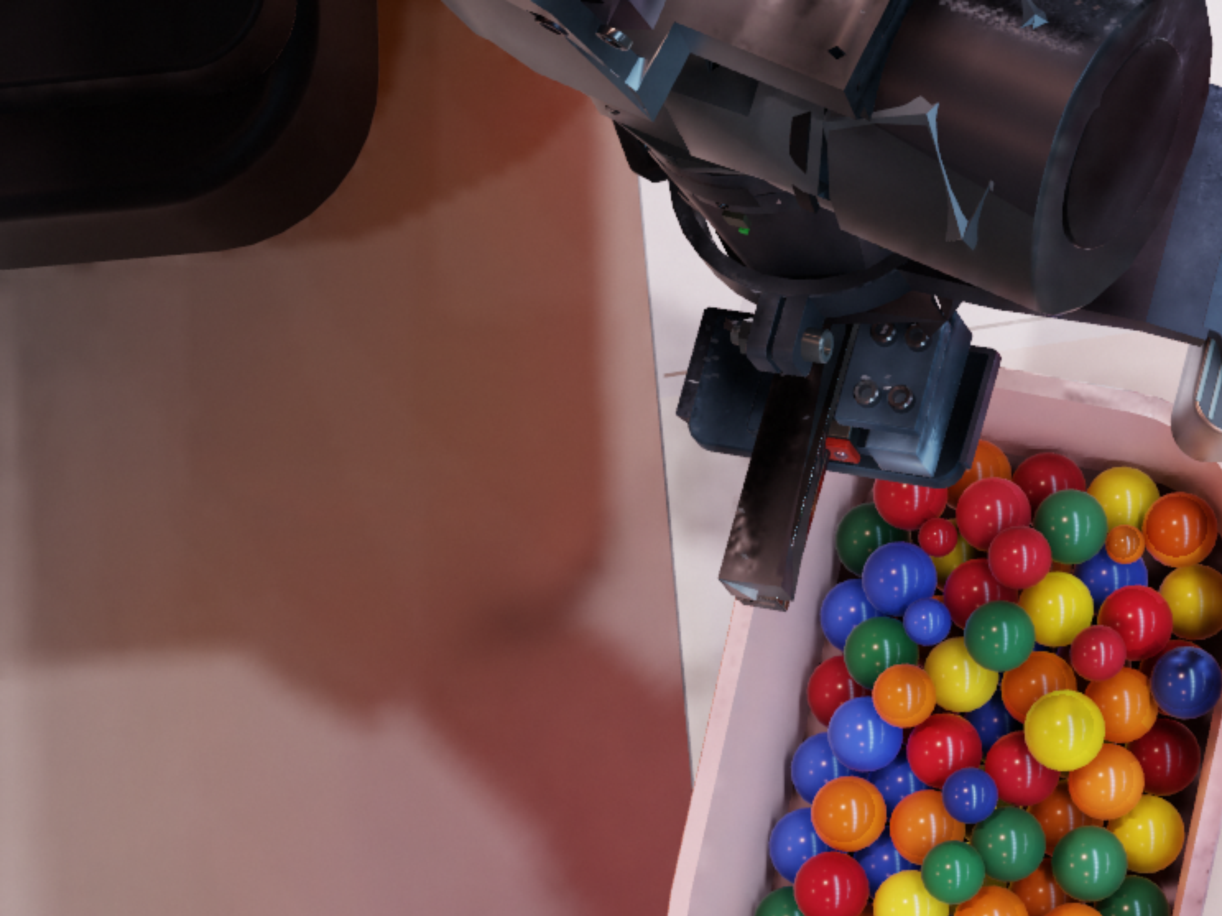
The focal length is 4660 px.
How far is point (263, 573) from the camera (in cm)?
193.1
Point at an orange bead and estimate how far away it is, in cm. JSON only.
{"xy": [1120, 793], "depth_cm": 105.4}
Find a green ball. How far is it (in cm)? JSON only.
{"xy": [1104, 864], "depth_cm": 105.2}
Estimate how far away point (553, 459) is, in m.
1.913
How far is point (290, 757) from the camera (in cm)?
191.8
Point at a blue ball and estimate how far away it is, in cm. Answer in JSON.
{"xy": [1178, 691], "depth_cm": 104.9}
